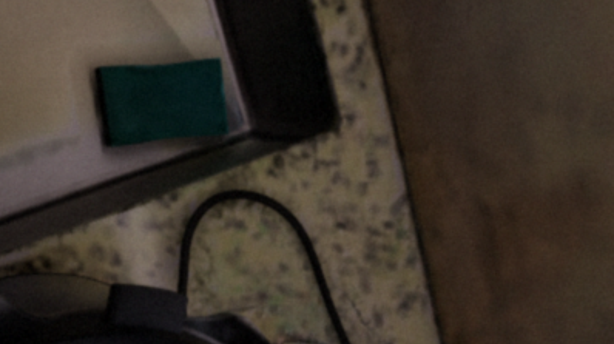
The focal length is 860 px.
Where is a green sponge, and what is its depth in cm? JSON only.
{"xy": [172, 102], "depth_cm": 76.1}
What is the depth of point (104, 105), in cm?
74.0
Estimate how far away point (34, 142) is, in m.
0.74
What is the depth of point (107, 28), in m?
0.75
